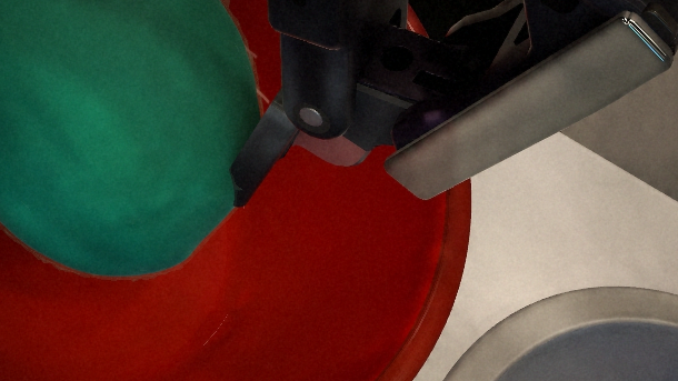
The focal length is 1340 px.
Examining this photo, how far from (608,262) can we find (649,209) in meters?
0.026

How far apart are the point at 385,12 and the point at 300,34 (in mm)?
22

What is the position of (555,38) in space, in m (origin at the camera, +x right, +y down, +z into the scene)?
(0.030, -0.021, 0.186)

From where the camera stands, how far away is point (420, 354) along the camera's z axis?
0.262 meters

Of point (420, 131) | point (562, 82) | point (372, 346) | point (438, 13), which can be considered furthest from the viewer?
point (438, 13)

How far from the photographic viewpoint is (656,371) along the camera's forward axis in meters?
0.404

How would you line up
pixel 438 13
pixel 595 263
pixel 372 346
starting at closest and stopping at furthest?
pixel 372 346 → pixel 595 263 → pixel 438 13

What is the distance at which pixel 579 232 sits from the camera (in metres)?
0.390

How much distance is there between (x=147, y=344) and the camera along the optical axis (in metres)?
0.297

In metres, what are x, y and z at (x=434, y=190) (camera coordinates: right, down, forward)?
(0.015, 0.000, 0.217)

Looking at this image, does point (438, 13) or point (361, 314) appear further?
point (438, 13)

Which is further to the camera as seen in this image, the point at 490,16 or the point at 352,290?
the point at 352,290

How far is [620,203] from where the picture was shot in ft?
1.316

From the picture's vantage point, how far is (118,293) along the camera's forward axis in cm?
30.0

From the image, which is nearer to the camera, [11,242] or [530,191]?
[11,242]

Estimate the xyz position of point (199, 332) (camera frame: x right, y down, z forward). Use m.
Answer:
(-0.032, 0.032, 0.302)

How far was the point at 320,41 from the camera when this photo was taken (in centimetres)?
19.9

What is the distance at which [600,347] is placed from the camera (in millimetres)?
393

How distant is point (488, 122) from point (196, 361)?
122 mm

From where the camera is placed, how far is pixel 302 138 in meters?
0.235

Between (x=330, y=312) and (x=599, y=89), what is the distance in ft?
0.402

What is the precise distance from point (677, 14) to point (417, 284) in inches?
4.40
